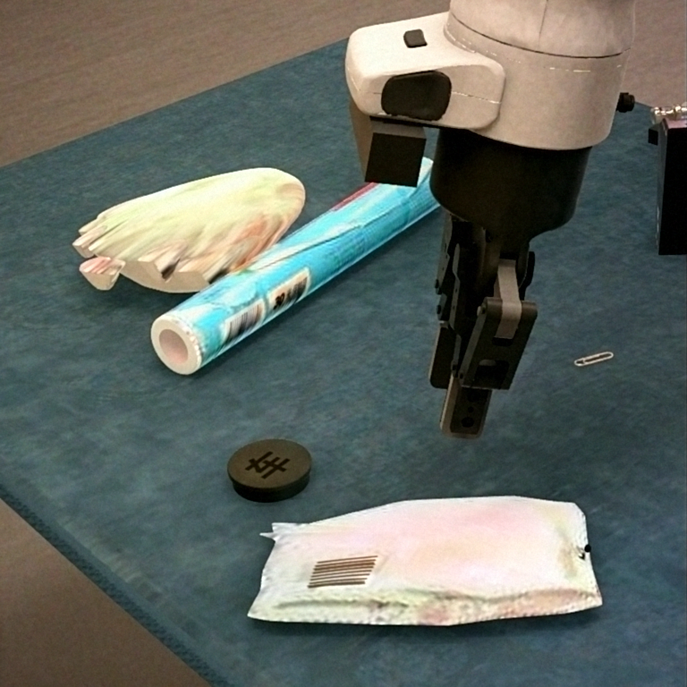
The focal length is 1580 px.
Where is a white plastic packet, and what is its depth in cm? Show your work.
Position in the image: (527, 566)
Endpoints: (263, 569), (589, 555)
Apparent size = sqrt((589 - 263)^2 + (569 - 555)^2) = 326 px
True size: about 18.3 cm
Depth = focal length * true size / apparent size = 1580 * 18.3 / 326 = 88.7 cm
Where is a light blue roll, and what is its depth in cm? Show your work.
Position in the image: (335, 244)
Endpoints: (282, 239), (315, 288)
Apparent size = sqrt((315 - 282)^2 + (288 - 239)^2) = 59 px
True size: about 4.4 cm
Depth = focal length * true size / apparent size = 1580 * 4.4 / 59 = 117.8 cm
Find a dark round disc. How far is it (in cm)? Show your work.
Position in the image: (269, 463)
Endpoints: (227, 470), (310, 470)
Apparent size = 310 - 227 = 83 px
True size: about 5.2 cm
Depth = focal length * true size / apparent size = 1580 * 5.2 / 83 = 99.0 cm
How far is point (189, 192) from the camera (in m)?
1.176
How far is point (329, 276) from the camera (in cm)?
118.2
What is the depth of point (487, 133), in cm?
73.3
